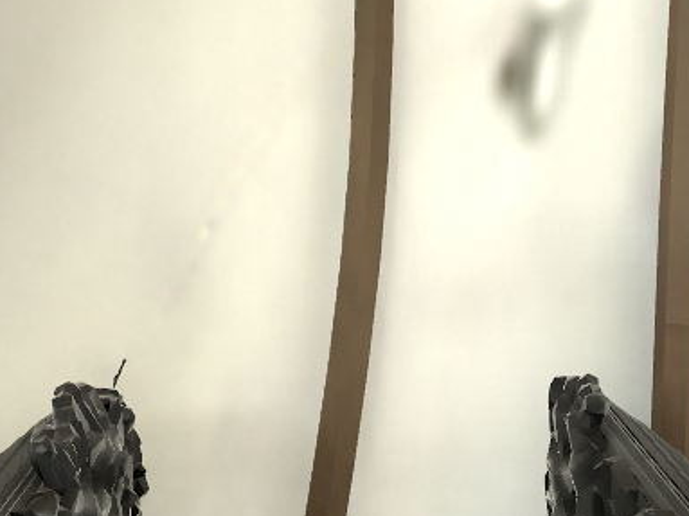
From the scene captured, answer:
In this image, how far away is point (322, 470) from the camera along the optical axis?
116 millimetres

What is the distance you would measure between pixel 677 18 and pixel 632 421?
5.7 cm

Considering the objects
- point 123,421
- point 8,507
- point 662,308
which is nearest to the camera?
point 8,507

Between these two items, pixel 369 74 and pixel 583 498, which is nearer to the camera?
pixel 583 498

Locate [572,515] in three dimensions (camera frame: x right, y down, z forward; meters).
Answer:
(0.017, 0.019, 0.086)

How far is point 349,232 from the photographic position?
0.12 metres

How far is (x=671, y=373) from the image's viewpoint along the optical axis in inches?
4.63

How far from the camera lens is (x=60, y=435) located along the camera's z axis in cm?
7.5

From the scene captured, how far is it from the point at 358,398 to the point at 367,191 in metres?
0.02

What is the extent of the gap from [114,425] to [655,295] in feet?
0.20

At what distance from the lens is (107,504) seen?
84 millimetres

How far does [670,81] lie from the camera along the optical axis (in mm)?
123

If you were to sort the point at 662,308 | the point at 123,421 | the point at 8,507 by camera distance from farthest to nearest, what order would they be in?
the point at 662,308, the point at 123,421, the point at 8,507

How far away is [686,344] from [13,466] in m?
0.07

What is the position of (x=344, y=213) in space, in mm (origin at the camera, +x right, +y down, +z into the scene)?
(0, -5, 122)

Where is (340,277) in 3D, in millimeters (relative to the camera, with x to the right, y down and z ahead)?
(0, 2, 119)

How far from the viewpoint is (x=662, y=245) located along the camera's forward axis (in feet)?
0.40

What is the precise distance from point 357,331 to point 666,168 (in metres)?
0.04

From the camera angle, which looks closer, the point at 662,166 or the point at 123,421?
the point at 123,421

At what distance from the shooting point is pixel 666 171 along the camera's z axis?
4.79 inches

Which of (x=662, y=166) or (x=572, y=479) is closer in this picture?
(x=572, y=479)

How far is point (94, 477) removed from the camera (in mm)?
83
